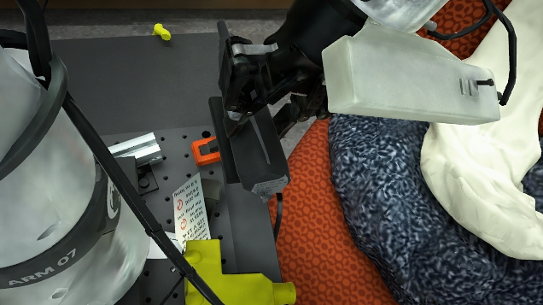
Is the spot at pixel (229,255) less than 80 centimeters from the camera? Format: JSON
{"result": true}

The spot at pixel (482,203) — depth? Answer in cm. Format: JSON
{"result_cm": 58.2}

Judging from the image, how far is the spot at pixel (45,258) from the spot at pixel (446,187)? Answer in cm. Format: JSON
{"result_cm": 55.3}

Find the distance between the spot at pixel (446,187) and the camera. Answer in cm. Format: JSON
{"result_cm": 63.4}

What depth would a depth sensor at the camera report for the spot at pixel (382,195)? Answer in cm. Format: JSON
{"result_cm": 67.3}

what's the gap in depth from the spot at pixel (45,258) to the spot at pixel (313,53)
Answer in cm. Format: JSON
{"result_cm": 3.8}

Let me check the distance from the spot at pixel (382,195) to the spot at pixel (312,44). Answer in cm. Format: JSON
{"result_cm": 43.9}

